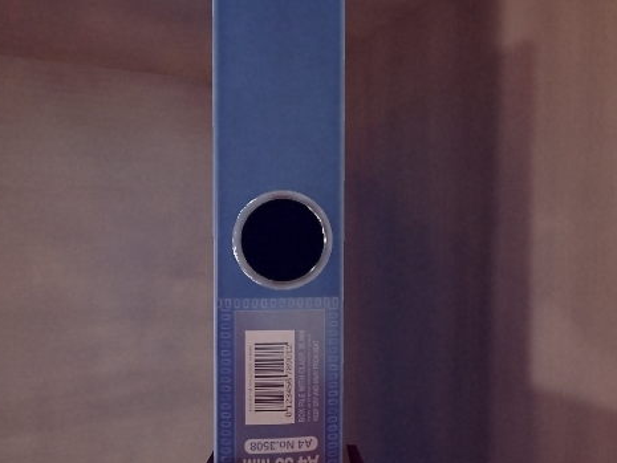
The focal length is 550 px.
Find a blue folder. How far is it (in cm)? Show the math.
Location: (283, 421)
Endpoints: (213, 251), (343, 251)
Span in the image = 343 - 213 = 130 px
Real span ≈ 3.8 cm
Distance from the camera = focal length · real span / span in the image = 550 · 3.8 / 130 = 16.1 cm
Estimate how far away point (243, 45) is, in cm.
15.5
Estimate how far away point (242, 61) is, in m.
0.155
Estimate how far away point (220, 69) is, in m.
0.155
